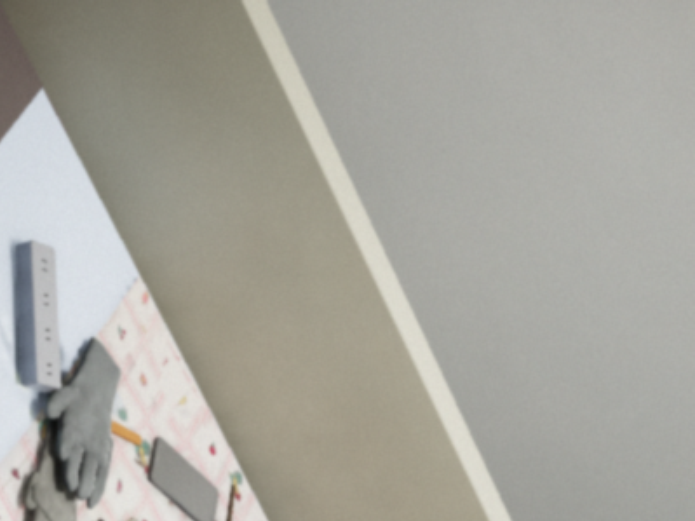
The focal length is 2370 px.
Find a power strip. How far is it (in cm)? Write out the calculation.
Location: (40, 373)
Endpoints: (35, 240), (41, 391)
Apparent size = sqrt((41 - 35)^2 + (391 - 240)^2) = 151 px
Real size: about 19.5 cm
Distance = focal length * real size / apparent size = 2370 * 19.5 / 151 = 306.1 cm
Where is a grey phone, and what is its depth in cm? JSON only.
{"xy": [183, 480], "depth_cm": 326.3}
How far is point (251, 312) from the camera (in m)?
3.252
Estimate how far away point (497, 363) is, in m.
4.320
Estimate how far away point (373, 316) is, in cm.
317.6
